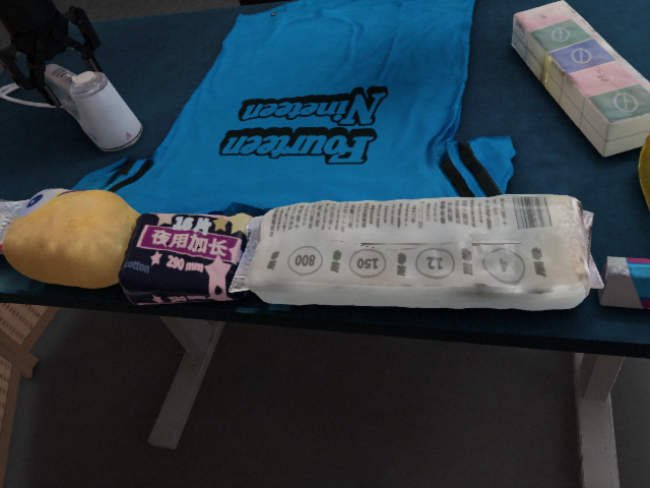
Please report the distance between the lens and the white steamer at (x=102, y=119). Give it in inches. Leave out the unit.
Answer: 31.5
How far away does the yellow plush toy at (x=62, y=246) sit from the point where this was shot (inches)? Leave out the unit.
Answer: 22.3
From this vantage point, how far off is the surface at (x=520, y=276) (inches)? Leave out the unit.
Answer: 18.2
